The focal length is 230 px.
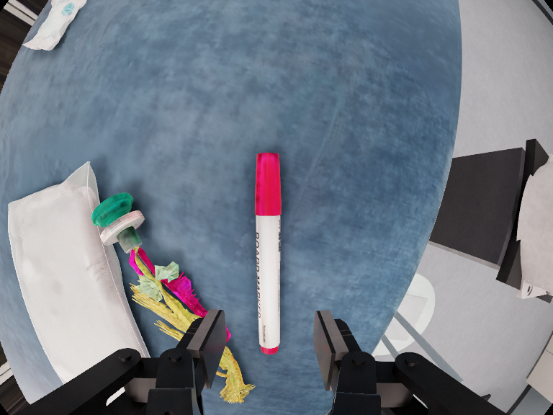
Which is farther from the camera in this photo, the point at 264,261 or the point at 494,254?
the point at 494,254

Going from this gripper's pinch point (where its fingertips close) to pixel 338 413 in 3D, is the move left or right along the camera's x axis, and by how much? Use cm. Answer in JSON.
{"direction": "right", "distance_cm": 1.8}

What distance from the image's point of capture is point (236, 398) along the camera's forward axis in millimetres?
163

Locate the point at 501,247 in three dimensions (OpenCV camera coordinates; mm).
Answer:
(242, 43, 165)

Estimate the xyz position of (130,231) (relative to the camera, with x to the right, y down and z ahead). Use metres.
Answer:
(-0.100, 0.017, 0.138)

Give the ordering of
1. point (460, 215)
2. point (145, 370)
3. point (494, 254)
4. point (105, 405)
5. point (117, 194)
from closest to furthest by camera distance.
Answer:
1. point (105, 405)
2. point (145, 370)
3. point (117, 194)
4. point (494, 254)
5. point (460, 215)

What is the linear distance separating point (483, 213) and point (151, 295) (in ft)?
1.160

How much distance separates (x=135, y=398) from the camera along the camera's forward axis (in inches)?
2.11

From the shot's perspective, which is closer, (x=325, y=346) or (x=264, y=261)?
(x=325, y=346)

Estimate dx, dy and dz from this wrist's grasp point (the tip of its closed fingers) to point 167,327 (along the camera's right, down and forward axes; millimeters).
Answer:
(-77, 27, 39)

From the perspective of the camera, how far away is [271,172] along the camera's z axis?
0.141 metres

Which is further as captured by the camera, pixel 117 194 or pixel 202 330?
pixel 117 194

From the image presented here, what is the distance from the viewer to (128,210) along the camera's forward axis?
148mm

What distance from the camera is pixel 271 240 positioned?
144mm

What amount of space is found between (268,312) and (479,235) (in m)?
0.259

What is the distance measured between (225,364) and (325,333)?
11.5 centimetres

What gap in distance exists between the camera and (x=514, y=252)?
151 mm

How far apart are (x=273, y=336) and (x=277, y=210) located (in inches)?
3.54

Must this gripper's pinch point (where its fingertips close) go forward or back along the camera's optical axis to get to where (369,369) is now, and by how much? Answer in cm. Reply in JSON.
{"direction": "back", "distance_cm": 4.6}

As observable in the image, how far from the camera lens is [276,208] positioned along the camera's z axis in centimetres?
14.3

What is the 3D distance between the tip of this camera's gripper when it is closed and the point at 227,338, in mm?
82

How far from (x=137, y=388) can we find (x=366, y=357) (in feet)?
0.269

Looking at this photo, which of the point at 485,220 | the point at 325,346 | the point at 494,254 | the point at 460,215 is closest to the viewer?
the point at 325,346

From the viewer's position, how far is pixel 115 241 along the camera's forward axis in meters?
0.143

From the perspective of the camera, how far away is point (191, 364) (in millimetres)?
62

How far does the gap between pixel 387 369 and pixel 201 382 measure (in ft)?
0.226

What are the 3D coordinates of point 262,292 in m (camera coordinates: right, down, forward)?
(-0.009, 0.056, 0.147)
